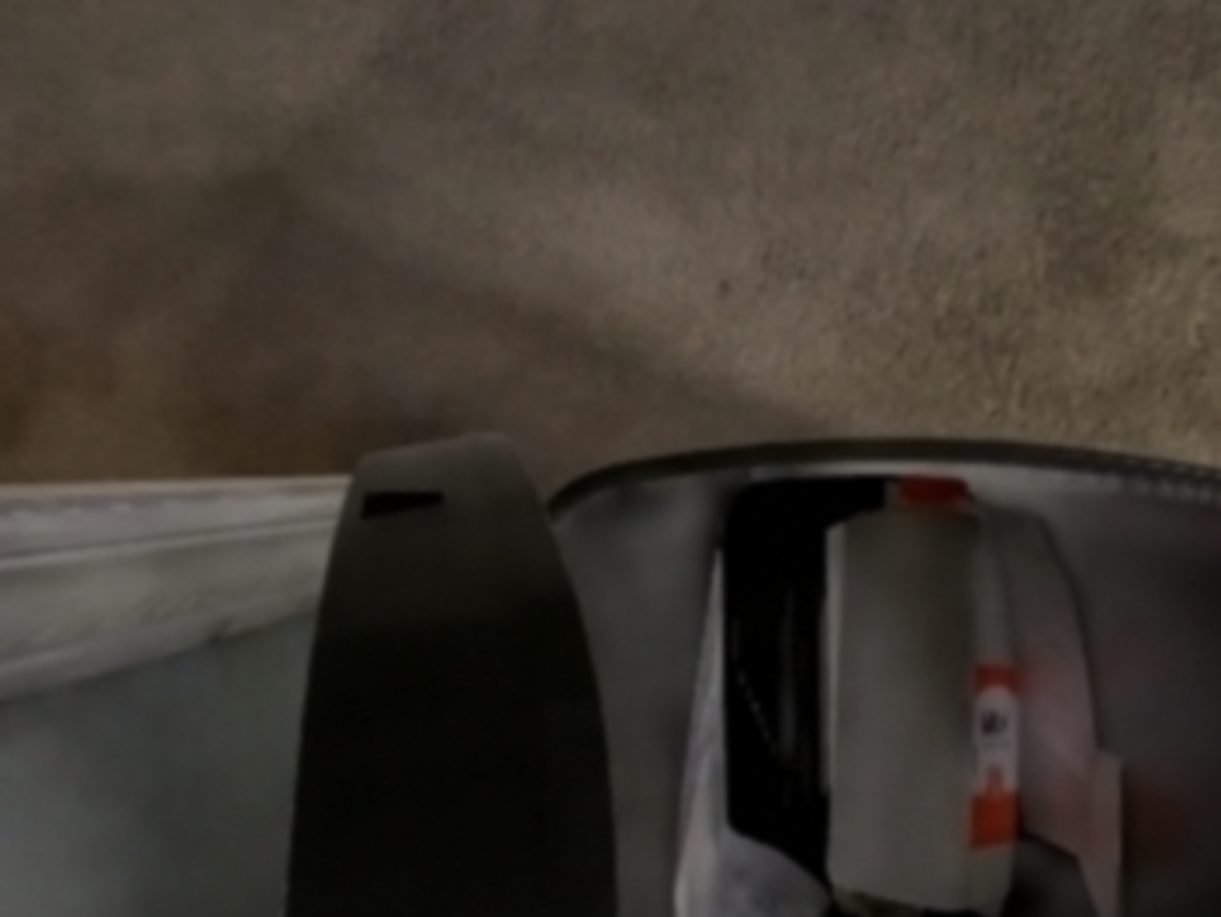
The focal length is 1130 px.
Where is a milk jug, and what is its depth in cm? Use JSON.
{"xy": [956, 690], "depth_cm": 62.6}
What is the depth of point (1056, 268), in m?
0.862
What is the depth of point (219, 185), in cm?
97.9
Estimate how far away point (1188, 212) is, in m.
0.845
